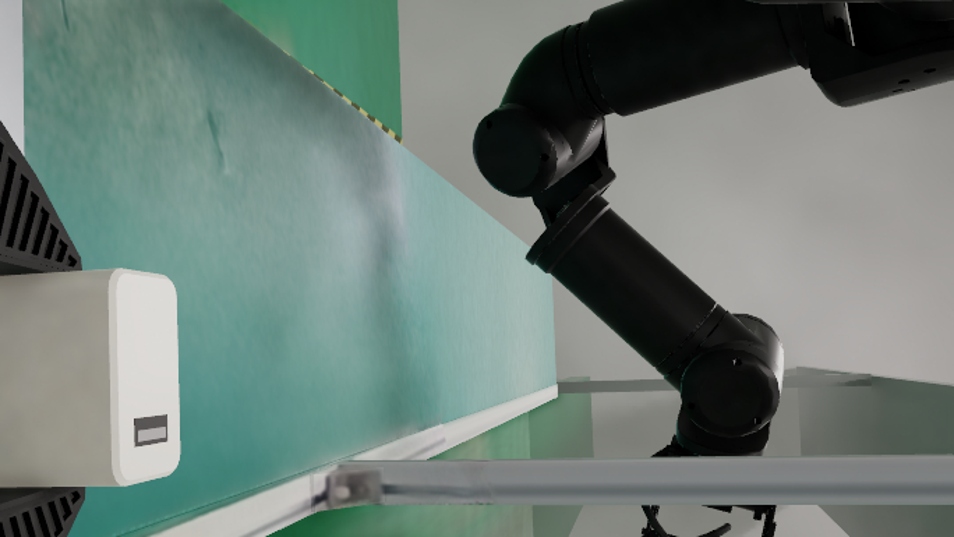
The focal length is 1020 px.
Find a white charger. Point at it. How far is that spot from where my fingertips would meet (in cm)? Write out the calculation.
Where the fingertips would meet: pixel (18, 380), depth: about 20.4 cm
White charger: pixel (88, 384), depth: about 18.0 cm
Ahead = object depth - fingertip depth = 18.0 - 20.4 = -2.4 cm
Right of the fingertips: about 2.2 cm
Down from the fingertips: about -0.1 cm
Straight-line distance = sqrt(ahead^2 + right^2 + down^2) = sqrt((-2.4)^2 + 2.2^2 + (-0.1)^2) = 3.3 cm
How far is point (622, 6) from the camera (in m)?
0.758
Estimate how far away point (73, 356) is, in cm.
18.1
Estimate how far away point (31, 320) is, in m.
0.183
